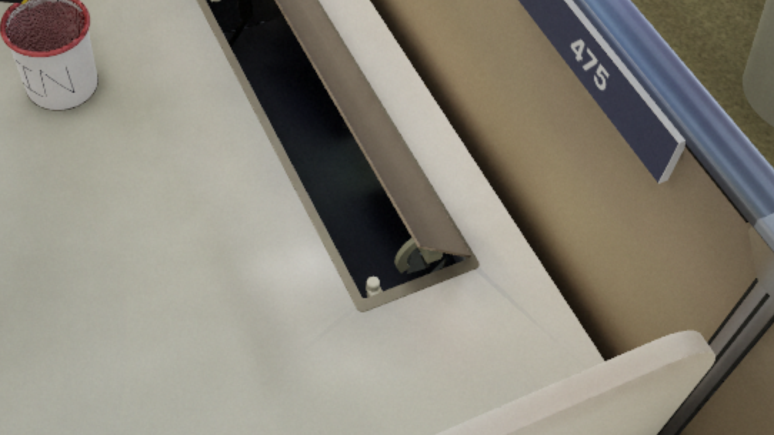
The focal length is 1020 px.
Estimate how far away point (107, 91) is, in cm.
113.0
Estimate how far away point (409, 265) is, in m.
1.046
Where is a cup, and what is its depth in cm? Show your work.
Pixel: (34, 39)
Edge pixels: (17, 66), (89, 34)
Span in pixels = sqrt((89 - 17)^2 + (66 - 34)^2) = 79 px
True span ≈ 8.4 cm
Depth = focal length * true span / span in pixels = 1020 * 8.4 / 79 = 108.5 cm
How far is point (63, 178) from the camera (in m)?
1.062
